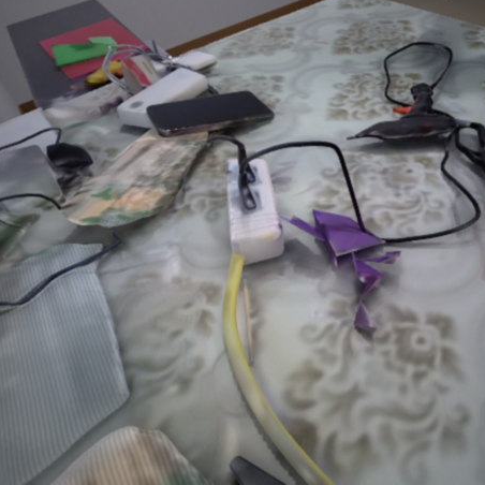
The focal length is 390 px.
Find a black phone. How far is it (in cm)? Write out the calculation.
Pixel: (222, 108)
Edge pixels: (151, 122), (264, 104)
Size in the image = sqrt((264 - 151)^2 + (122 - 104)^2) = 114 px
Real size: about 17.2 cm
Distance = focal length * real size / size in the image = 390 * 17.2 / 114 = 58.8 cm
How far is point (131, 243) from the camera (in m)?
0.447
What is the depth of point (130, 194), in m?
0.459
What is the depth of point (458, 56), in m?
0.644
